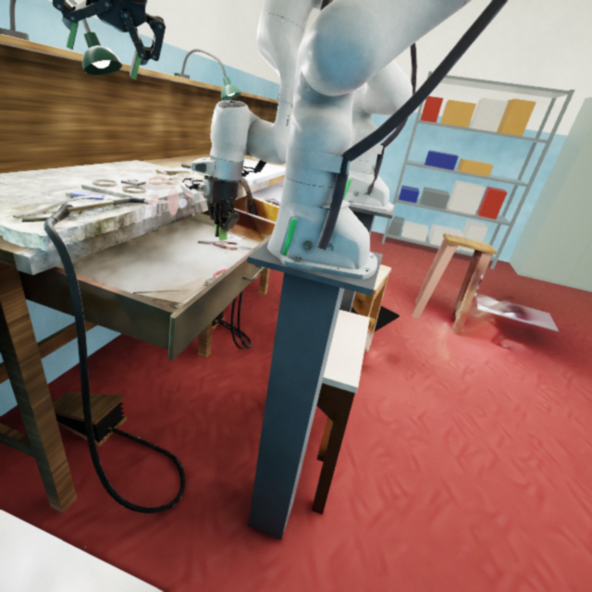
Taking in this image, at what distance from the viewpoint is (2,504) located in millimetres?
1048

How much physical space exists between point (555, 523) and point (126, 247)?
178.6 cm

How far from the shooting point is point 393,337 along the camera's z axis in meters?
2.220

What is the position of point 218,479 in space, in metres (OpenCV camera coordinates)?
(-0.275, 0.653, 1.216)

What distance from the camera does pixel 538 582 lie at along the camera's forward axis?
3.527 ft

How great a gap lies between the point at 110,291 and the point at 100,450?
0.868 m

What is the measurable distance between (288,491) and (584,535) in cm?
113.9

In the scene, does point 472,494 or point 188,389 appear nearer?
point 472,494

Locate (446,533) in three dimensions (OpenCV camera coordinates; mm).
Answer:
(513, 809, 1167)

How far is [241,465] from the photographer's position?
4.184 feet

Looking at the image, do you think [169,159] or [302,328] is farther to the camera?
[169,159]

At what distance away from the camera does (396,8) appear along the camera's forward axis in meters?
0.457

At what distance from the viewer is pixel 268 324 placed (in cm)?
214.0

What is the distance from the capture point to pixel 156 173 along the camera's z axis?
1.162m

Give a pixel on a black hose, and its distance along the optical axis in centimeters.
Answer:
(81, 341), 69.3 centimeters

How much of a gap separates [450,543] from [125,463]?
114.5 cm

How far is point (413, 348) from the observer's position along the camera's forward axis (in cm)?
214.0

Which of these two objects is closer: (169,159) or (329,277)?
(329,277)
